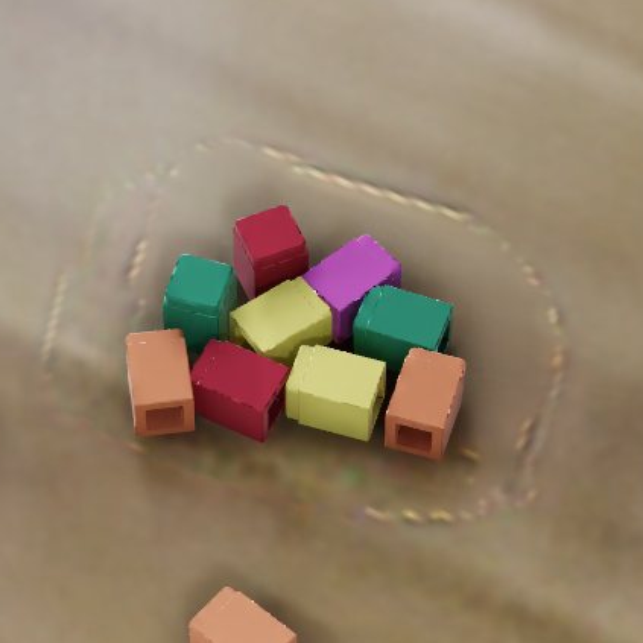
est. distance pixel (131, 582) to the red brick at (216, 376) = 29 millimeters
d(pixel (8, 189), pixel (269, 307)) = 45 millimeters
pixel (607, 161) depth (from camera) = 488 millimeters
